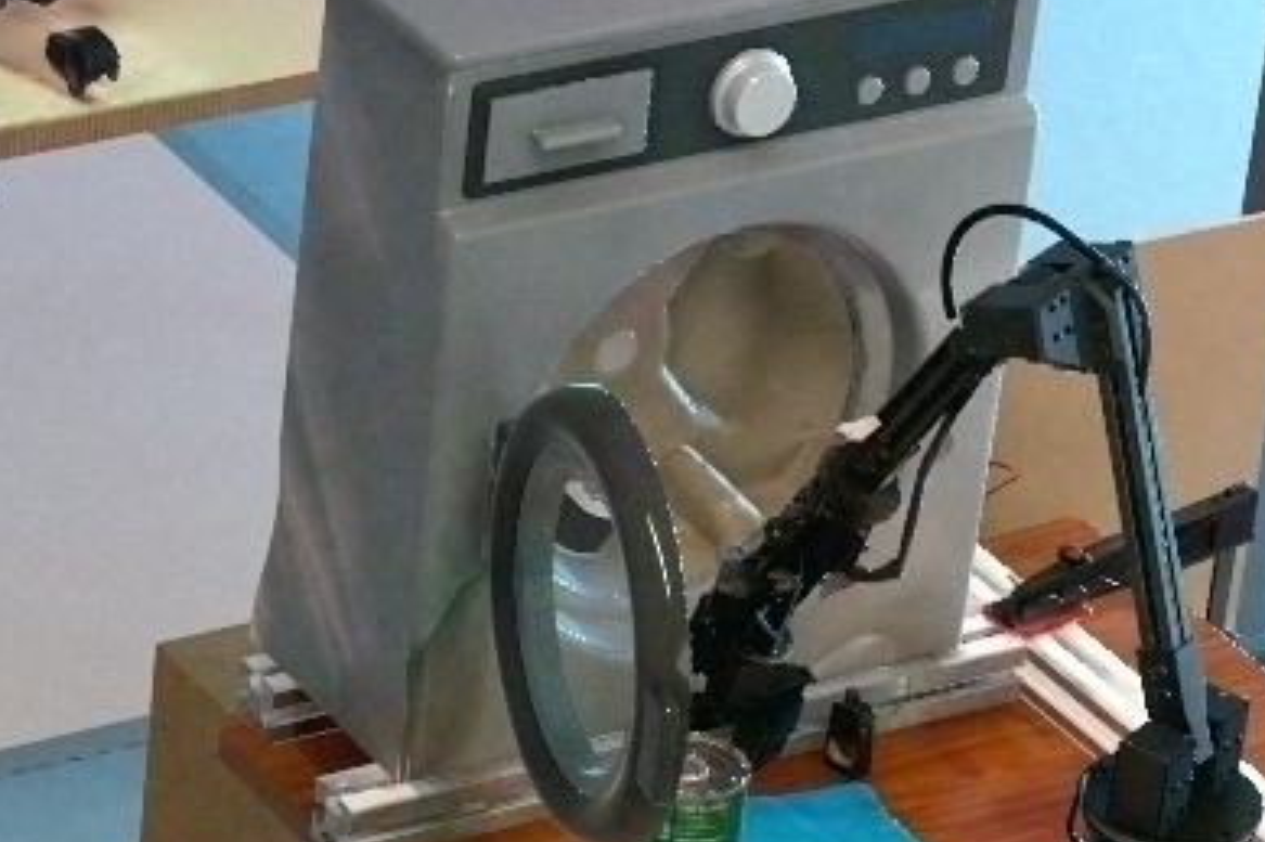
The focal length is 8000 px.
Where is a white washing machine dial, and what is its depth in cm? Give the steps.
Position in the image: (746, 92)
Edges: (721, 126), (786, 61)
Size in the image = √((786 − 721)² + (126 − 61)²) = 92 px
Actual size ≈ 5.0 cm
Distance from the camera = focal length × actual size ÷ size in the image = 8000 × 5.0 ÷ 92 = 434.8 cm
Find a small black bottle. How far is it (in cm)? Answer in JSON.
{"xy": [856, 720], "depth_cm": 452.3}
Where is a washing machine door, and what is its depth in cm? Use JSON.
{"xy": [564, 697], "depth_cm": 429.2}
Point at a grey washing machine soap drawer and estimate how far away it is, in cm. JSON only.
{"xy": [564, 112], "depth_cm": 425.3}
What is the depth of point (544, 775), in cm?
428.4
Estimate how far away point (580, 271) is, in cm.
429.9
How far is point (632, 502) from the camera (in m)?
4.134
